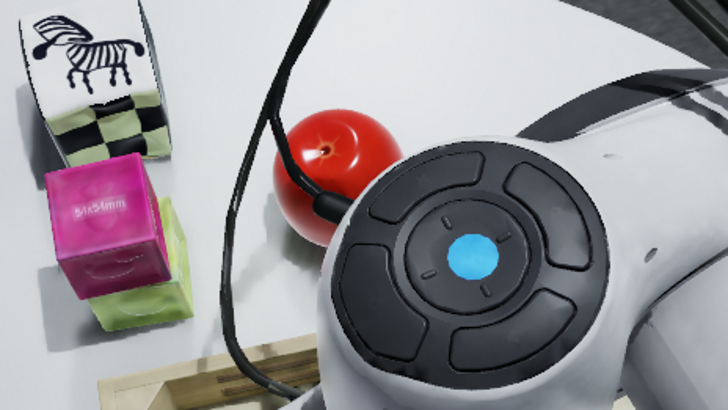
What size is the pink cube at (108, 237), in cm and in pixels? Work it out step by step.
Physical size ~ 7.4 cm
Endpoints: (92, 163), (120, 292)
Apparent size = sqrt((120 - 92)**2 + (292 - 163)**2) = 132 px
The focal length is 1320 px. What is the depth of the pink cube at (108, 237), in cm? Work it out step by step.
Distance = focal length * physical size / apparent size = 1320 * 7.4 / 132 = 74.0 cm
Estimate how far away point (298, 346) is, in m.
0.693
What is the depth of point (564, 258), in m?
0.330
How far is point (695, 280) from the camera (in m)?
0.365
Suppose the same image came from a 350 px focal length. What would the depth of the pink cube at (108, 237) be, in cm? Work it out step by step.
Distance = focal length * physical size / apparent size = 350 * 7.4 / 132 = 19.6 cm
